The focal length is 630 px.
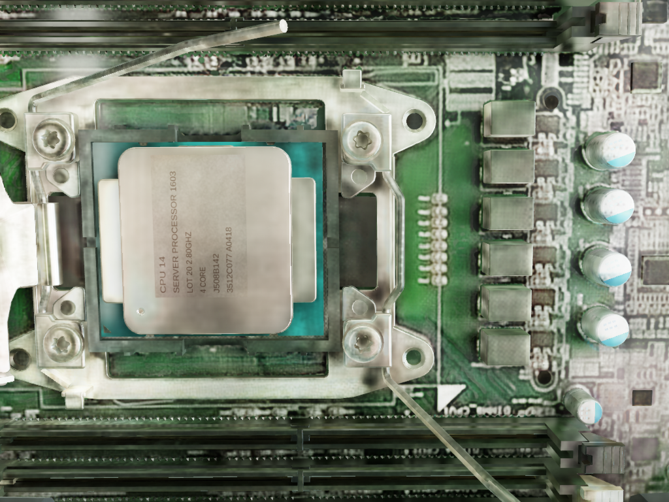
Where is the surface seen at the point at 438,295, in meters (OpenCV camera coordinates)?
(0.025, 0.011, 0.153)

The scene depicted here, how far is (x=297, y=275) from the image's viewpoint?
0.478 ft

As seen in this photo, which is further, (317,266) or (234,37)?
(317,266)

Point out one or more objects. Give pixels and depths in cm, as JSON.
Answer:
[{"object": "cpu", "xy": [259, 223], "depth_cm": 14.3}]

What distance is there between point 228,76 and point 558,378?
10.7 centimetres

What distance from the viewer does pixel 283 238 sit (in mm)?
143

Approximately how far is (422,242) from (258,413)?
5.8 centimetres

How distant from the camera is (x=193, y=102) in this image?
148 millimetres

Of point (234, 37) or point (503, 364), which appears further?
point (503, 364)

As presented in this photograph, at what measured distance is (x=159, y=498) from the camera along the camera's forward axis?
0.158 m

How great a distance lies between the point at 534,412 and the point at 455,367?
0.074 feet

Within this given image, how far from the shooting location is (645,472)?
157 millimetres

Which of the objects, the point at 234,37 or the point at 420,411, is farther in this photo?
the point at 420,411

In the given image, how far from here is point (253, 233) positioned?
0.143 metres

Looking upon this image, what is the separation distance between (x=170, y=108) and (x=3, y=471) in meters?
0.095

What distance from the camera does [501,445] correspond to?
0.151 meters

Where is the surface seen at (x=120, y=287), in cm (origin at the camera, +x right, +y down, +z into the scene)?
(-4.9, 0.9, 14.6)

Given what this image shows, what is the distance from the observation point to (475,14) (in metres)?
0.146
